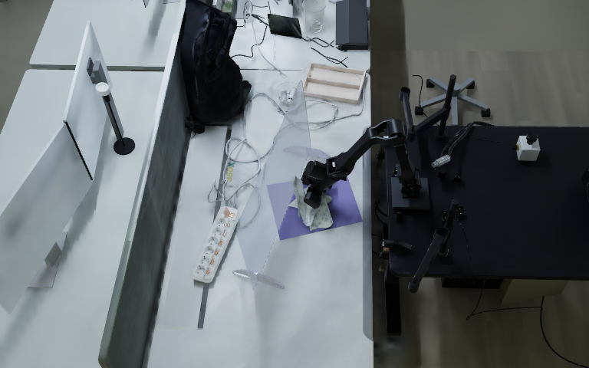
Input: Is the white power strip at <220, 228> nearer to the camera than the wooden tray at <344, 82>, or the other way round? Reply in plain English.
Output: The white power strip is in front.
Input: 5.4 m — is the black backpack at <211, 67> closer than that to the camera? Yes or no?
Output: yes
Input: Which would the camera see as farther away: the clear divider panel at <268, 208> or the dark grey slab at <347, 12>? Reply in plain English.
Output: The dark grey slab, by depth.
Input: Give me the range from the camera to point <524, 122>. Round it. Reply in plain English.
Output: Estimated at 3.8 m.
